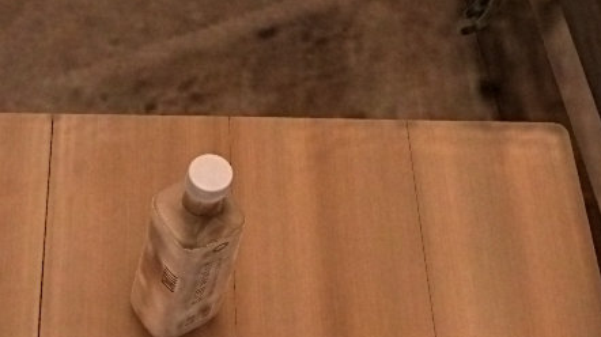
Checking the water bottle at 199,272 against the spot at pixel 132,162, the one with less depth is the water bottle at 199,272.
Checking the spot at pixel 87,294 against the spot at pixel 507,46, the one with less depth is the spot at pixel 87,294.
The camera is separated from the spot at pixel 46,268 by 110 centimeters.
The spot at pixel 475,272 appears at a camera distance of 113 centimeters.
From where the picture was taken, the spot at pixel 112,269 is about 110 centimeters away.
